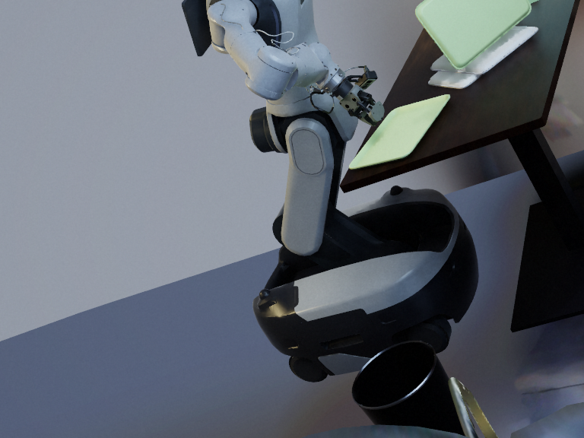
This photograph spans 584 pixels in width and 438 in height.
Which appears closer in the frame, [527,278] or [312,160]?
[312,160]

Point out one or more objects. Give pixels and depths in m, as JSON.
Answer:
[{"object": "green tray", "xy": [418, 120], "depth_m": 2.793}, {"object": "white tray", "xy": [458, 79], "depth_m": 2.845}]

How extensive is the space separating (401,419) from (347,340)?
0.559 meters

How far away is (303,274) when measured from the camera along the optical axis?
360.5cm

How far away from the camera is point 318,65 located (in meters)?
2.655

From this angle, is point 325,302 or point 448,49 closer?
point 448,49

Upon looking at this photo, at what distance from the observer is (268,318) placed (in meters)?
3.273

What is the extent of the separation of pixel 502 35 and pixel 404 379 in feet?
3.360

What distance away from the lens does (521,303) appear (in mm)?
3155

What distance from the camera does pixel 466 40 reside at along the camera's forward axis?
2774 millimetres

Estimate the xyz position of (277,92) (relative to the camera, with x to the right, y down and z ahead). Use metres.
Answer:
(-0.037, -0.314, 2.471)

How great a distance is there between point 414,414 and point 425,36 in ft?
4.471

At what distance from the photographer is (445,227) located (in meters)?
3.323

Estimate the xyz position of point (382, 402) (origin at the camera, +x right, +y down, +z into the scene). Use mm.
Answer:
(260, 529, 2872)

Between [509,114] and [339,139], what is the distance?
66.9 cm

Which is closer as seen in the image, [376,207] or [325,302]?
[325,302]

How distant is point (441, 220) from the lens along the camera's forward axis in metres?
3.322

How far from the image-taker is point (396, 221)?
11.119 ft
